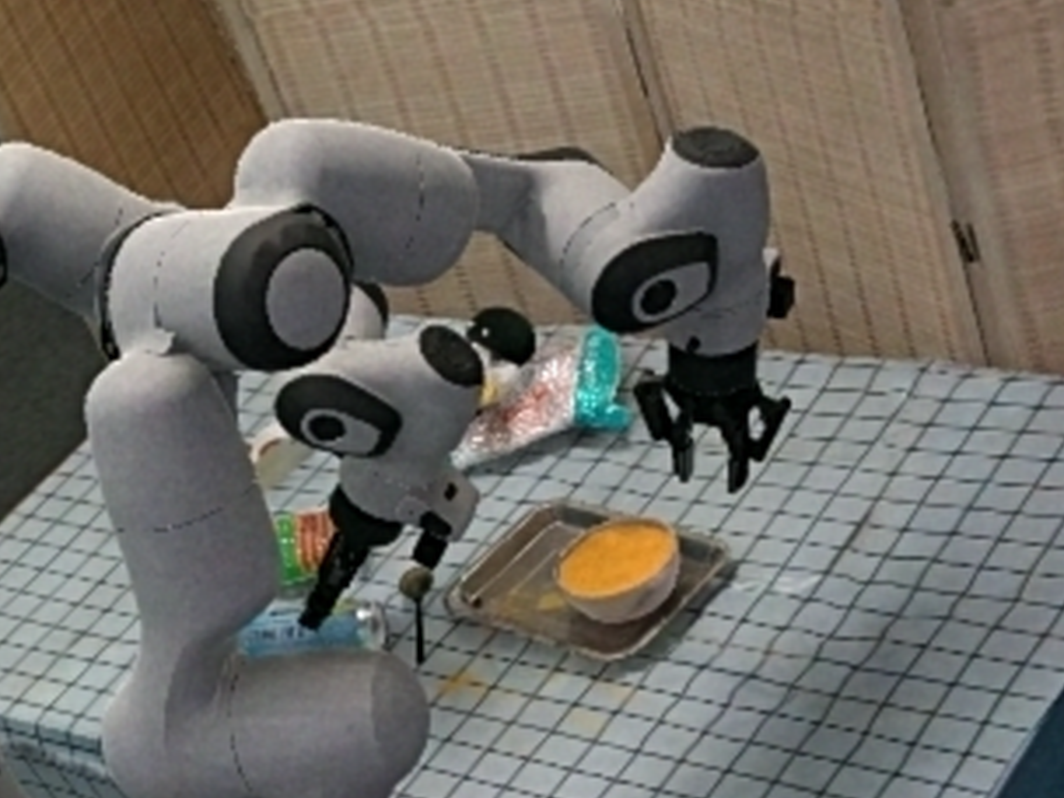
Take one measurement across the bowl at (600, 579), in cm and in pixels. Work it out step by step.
Actual span ~ 11.6 cm
Edge pixels: (567, 596), (678, 541)
Span in the image = sqrt((678 - 567)**2 + (596 - 541)**2) = 124 px
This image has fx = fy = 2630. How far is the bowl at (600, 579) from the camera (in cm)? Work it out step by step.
Distance = focal length * actual span / span in the image = 2630 * 11.6 / 124 = 246.0 cm
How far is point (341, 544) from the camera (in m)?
2.438
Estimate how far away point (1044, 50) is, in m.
2.383
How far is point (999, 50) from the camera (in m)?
2.390
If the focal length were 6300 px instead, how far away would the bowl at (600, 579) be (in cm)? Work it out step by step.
Distance = focal length * actual span / span in the image = 6300 * 11.6 / 124 = 589.4 cm
